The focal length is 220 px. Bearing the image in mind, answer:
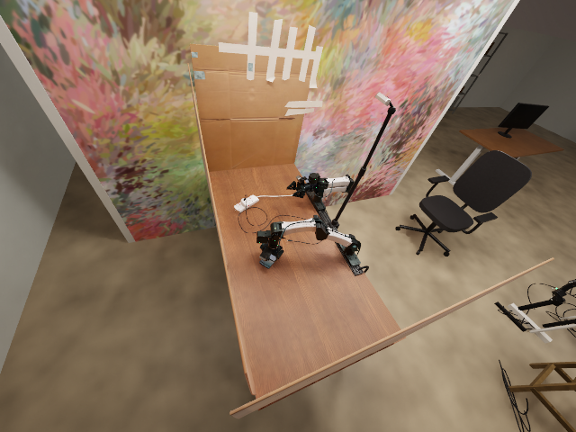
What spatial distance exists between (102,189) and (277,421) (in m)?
2.029

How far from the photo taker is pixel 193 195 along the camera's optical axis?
6.557ft

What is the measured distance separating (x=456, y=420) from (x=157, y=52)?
3052mm

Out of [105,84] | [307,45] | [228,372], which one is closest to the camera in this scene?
[105,84]

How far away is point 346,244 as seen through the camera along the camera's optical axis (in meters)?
1.338

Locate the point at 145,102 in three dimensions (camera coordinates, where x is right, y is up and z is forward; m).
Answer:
(-0.872, 0.696, 1.360)

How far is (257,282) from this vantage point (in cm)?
127.6

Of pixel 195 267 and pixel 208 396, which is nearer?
pixel 208 396

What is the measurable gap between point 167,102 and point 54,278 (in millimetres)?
1736

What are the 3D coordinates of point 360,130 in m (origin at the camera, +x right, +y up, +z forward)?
(0.703, 0.825, 2.158)

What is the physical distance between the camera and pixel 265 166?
2038mm

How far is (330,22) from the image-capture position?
140.7cm

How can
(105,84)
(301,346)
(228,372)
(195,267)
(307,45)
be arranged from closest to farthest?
(301,346) < (105,84) < (307,45) < (228,372) < (195,267)

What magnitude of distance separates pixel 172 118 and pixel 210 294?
1.402m

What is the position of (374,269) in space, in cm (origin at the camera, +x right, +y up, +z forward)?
(91.5, -56.4, 234.4)

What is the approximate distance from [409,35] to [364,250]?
192.4 cm

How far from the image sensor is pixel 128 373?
4.881ft

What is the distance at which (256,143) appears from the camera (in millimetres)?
1832

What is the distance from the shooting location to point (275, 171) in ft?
6.593

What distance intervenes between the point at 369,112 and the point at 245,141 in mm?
1172

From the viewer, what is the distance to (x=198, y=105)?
4.827 feet

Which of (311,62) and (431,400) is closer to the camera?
(311,62)

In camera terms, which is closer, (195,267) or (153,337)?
(153,337)
